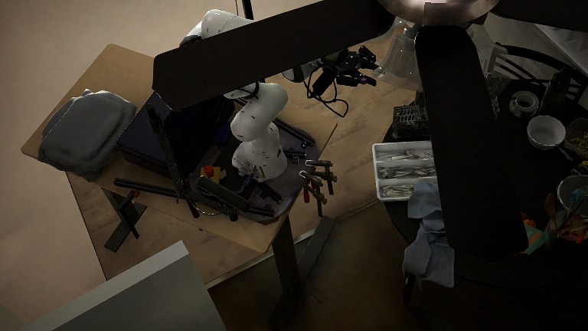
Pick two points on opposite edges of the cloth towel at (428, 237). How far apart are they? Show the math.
Real size ≈ 42.2 cm
Edge pixels: (427, 280), (430, 182)
Size in the image = √((430 − 427)² + (280 − 182)²) = 98 px
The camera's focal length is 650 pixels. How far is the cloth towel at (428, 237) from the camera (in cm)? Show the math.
Depth = focal length × real size / size in the image = 650 × 42.2 / 98 = 279.9 cm
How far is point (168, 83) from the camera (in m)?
1.395
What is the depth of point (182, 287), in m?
1.348
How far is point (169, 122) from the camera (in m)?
2.410
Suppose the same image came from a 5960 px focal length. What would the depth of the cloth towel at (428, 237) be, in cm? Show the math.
Depth = focal length × real size / size in the image = 5960 × 42.2 / 98 = 2566.4 cm
